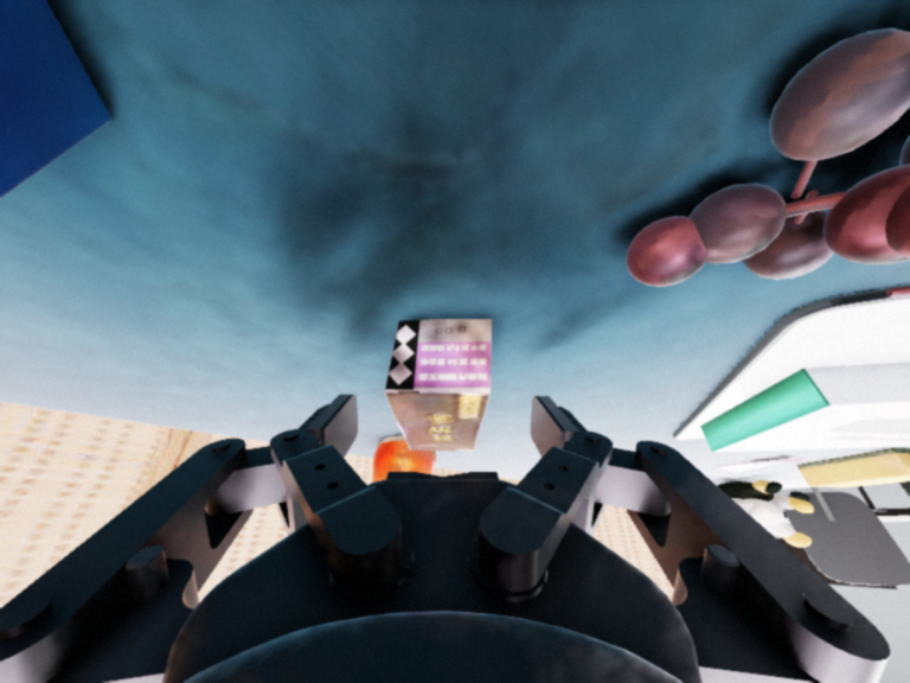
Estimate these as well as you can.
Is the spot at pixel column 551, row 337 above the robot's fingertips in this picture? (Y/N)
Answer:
Y.
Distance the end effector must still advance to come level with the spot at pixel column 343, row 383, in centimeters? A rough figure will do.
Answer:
5 centimeters along the approach axis.
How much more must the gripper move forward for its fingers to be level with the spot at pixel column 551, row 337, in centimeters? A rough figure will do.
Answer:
About 1 centimeter, forward only.
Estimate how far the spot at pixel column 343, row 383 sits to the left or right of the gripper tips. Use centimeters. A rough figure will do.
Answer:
7 centimeters to the left, more or less.
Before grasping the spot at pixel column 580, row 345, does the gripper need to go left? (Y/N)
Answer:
N
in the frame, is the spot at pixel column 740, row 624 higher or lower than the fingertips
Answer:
In the frame, the spot at pixel column 740, row 624 appears lower than the fingertips.
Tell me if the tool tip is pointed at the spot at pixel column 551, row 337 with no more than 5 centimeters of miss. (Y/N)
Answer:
N
